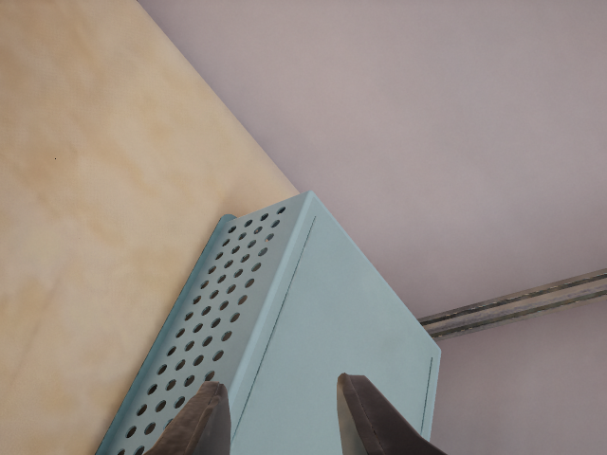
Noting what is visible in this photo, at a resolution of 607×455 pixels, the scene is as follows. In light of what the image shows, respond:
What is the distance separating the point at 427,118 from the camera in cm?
54.8

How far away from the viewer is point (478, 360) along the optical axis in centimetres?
63.5

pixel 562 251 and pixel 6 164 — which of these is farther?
pixel 562 251

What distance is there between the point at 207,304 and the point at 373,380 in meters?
0.13

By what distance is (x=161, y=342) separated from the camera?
1.429 ft

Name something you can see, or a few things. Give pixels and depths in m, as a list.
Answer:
- blue plastic basket [279, 392]: 0.384 m

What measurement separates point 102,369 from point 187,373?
0.05 metres

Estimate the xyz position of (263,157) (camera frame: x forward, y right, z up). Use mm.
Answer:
(596, -36, 62)

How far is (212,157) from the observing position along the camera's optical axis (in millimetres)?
541

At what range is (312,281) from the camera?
44.5 cm

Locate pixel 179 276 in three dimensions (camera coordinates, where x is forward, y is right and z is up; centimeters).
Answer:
(47.0, -8.7, -3.4)

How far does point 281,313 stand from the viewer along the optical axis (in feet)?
1.33

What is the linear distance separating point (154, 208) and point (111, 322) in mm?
94

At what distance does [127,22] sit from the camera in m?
0.51

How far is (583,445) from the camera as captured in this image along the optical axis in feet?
1.66

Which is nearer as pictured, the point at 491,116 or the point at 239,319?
the point at 239,319

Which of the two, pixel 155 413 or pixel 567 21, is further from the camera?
pixel 567 21

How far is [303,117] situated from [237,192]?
0.09 meters
